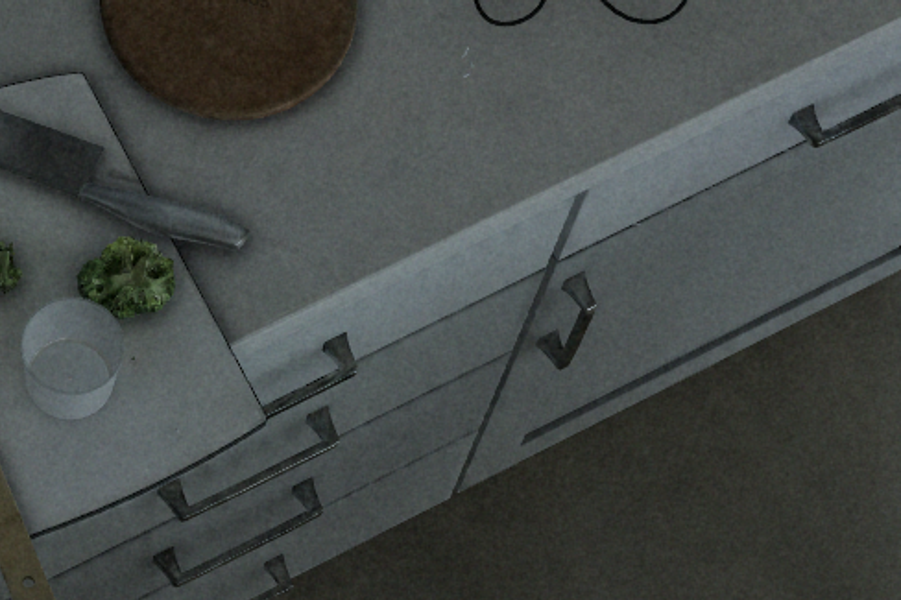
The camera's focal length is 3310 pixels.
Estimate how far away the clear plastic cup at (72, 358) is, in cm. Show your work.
Physical span ~ 8.3 cm
Edge pixels: (72, 297), (72, 419)
Span in pixels = 419 - 297 = 122 px
Distance from the camera = focal length * physical span / span in pixels = 3310 * 8.3 / 122 = 225.2 cm
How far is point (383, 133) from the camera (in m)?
2.33
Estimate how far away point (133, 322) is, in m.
2.25
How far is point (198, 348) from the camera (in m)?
2.25
